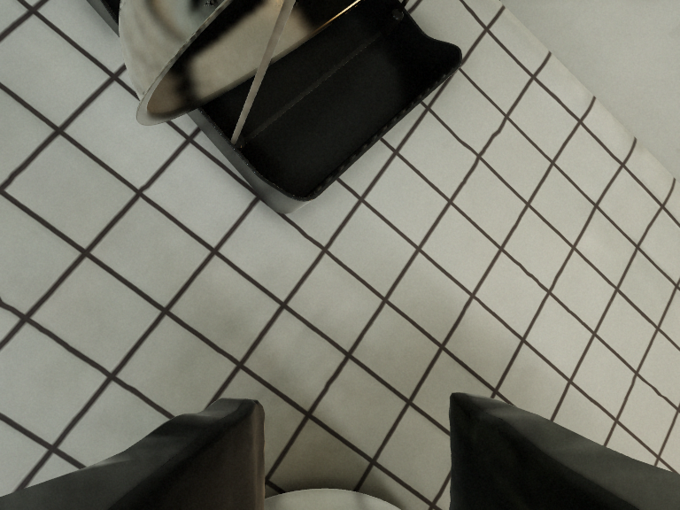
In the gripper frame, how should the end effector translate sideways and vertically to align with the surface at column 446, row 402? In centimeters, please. 6.2 to the right, 7.8 down
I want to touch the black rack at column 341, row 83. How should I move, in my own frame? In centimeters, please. 0.1 to the left, 11.4 up, 23.6 forward
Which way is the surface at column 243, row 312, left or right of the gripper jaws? left
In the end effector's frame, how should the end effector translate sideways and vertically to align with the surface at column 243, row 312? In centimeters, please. 5.4 to the left, 1.7 down
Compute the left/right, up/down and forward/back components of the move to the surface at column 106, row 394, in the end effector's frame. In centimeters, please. 11.5 to the left, 5.1 down, 16.4 forward
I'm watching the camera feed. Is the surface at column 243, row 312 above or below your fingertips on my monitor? above
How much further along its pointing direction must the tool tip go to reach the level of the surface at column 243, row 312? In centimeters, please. 19.4
